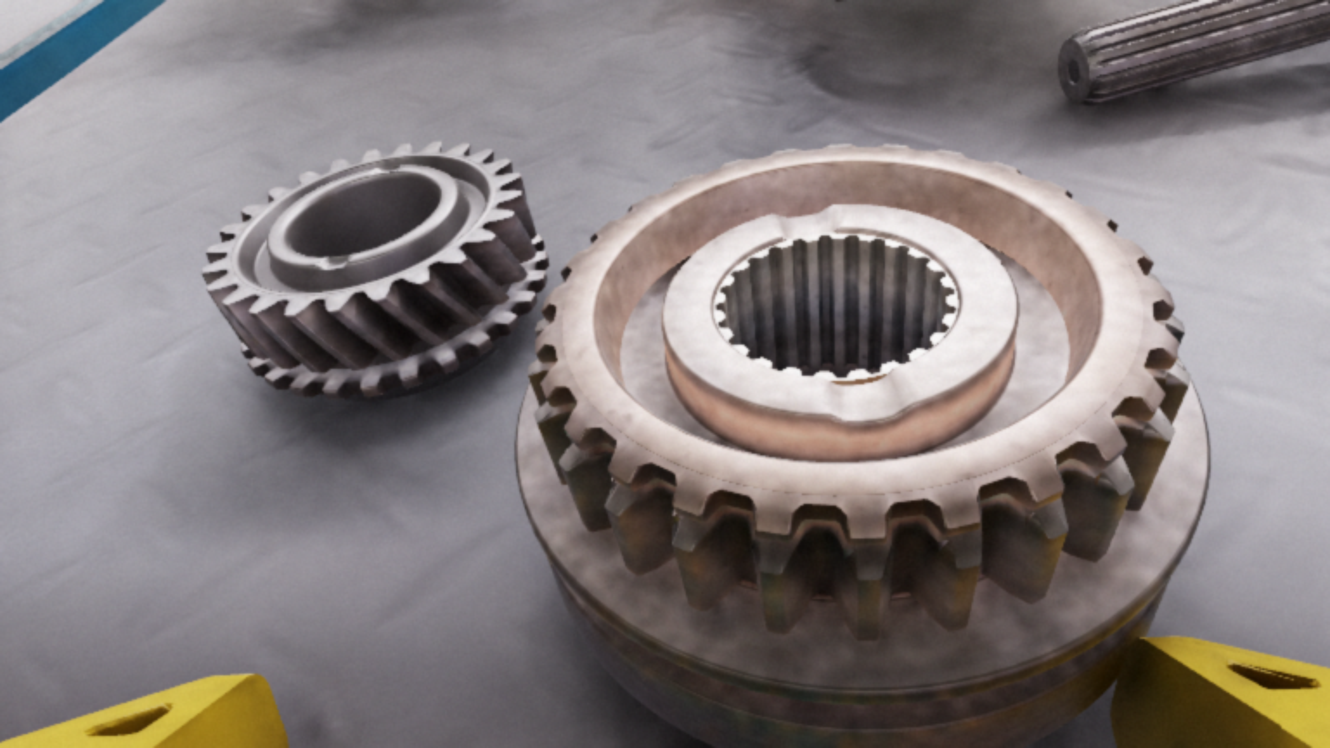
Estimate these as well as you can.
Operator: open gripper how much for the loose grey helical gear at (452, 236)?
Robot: 6.3 cm
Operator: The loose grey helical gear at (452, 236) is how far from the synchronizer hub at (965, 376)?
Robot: 11.5 cm
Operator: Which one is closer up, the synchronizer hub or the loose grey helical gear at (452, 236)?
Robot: the synchronizer hub
